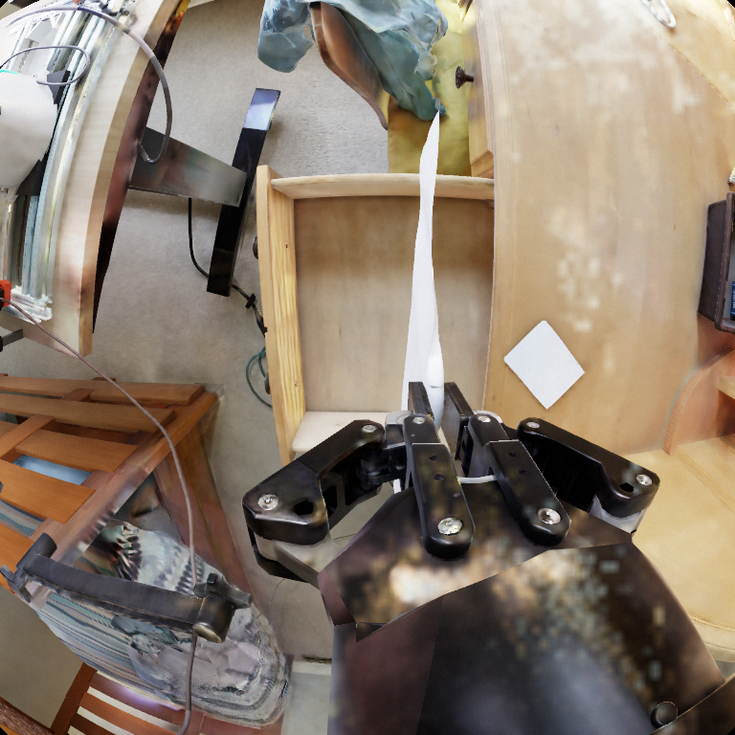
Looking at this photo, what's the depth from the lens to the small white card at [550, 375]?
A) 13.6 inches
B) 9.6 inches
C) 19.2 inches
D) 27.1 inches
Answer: A
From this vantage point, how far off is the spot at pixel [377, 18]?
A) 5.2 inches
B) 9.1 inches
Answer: B
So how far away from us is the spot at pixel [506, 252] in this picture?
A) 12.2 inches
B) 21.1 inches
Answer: A
